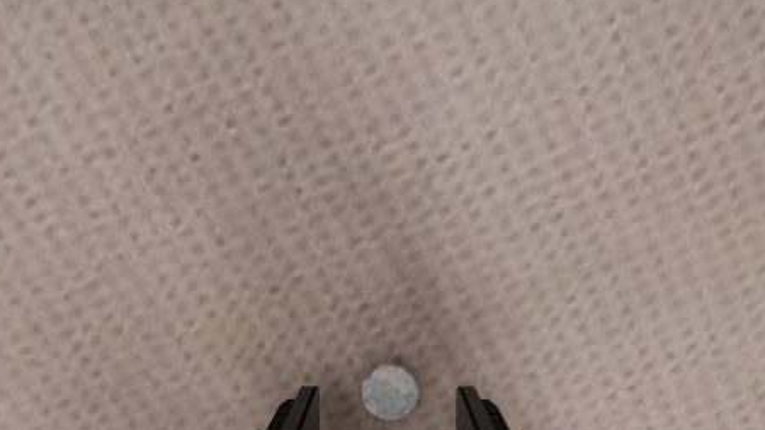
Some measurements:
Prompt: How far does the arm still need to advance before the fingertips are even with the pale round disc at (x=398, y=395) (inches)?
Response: The pale round disc at (x=398, y=395) is 1.2 inches ahead.

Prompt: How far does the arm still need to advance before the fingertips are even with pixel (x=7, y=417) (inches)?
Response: Pixel (x=7, y=417) is 1.5 inches ahead.

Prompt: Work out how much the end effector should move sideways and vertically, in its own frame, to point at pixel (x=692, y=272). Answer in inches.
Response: The alignment correction needed for pixel (x=692, y=272) in gripper coordinates is 5.9 inches right and 2.0 inches up.

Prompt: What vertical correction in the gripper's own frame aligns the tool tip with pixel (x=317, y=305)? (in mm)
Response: For the arm to point straight at pixel (x=317, y=305), its up/down shift in the gripper frame is 34 millimetres up.

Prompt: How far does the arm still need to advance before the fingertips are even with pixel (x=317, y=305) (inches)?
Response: Pixel (x=317, y=305) is 1.5 inches ahead.

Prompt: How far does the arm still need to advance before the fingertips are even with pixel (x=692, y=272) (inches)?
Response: Pixel (x=692, y=272) is 1.5 inches ahead.

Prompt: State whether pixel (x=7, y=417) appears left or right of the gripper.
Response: Going by the photo, left.

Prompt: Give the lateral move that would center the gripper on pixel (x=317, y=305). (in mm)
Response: From here, 35 millimetres left.

